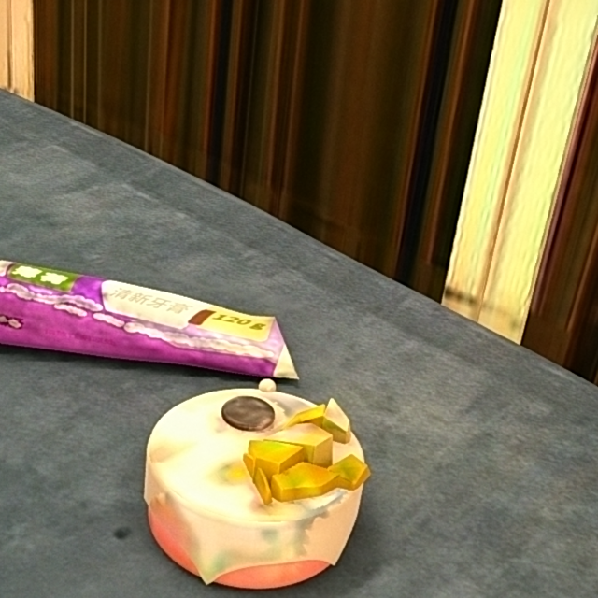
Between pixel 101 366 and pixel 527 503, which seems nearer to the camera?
pixel 527 503

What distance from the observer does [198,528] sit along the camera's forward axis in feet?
0.926

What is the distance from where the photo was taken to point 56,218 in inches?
20.37

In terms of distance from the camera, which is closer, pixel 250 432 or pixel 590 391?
pixel 250 432

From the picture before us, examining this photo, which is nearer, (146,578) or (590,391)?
(146,578)

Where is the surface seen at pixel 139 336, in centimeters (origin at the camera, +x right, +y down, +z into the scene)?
(-6.5, 1.5, 38.7)

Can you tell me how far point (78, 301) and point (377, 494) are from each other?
0.471ft

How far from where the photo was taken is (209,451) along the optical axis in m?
0.301

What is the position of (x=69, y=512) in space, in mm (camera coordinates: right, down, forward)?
(-75, 70, 312)

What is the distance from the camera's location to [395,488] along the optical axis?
34.5cm

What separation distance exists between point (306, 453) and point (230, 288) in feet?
0.620

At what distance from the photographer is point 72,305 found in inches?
15.15

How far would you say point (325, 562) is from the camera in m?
0.300

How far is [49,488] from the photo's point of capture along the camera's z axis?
1.056 feet

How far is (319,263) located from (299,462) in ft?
0.747

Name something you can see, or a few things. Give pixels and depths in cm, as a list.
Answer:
- tube (79,300): 38.6 cm

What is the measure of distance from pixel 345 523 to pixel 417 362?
14.2 cm

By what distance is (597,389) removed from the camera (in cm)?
42.5
